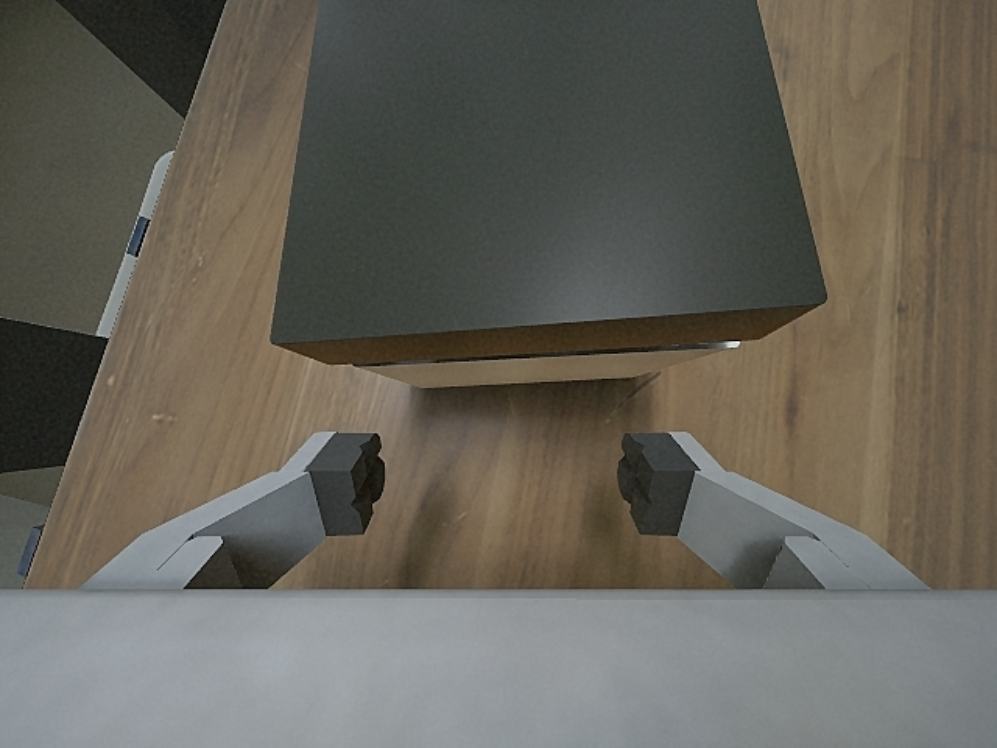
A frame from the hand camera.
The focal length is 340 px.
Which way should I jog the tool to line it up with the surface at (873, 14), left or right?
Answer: Right
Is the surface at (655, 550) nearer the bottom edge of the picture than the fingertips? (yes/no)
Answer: Yes
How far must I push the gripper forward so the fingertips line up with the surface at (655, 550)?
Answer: Roughly 1.7 in
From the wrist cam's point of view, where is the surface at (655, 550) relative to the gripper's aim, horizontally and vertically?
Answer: Right by 2.9 in, down by 3.4 in
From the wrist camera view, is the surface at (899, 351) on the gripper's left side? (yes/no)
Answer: No
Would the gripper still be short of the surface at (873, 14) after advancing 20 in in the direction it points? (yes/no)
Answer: No
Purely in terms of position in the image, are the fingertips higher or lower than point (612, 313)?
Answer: Lower
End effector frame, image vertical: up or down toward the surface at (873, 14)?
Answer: Up
